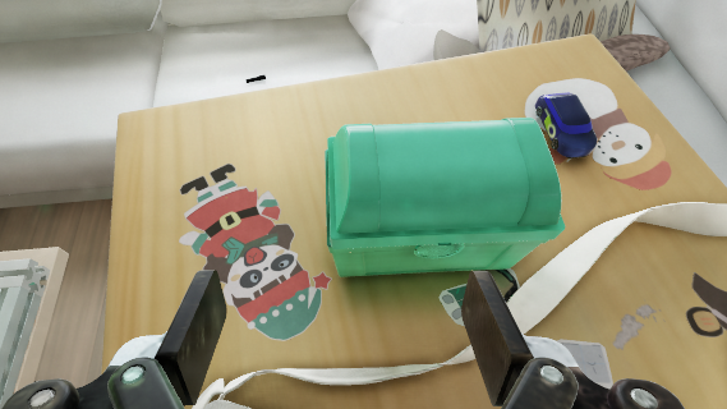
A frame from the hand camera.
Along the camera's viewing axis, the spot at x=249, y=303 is 0.268 metres out.
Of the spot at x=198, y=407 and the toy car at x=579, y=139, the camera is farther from the toy car at x=579, y=139.
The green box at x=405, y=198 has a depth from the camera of 0.208 metres.
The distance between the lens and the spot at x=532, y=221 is 0.224 metres.
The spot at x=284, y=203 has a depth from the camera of 0.314 metres.
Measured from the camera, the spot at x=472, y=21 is 1.167 metres away.
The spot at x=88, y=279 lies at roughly 1.254 metres from the camera.
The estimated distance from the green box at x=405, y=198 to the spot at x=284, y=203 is 0.138 metres.
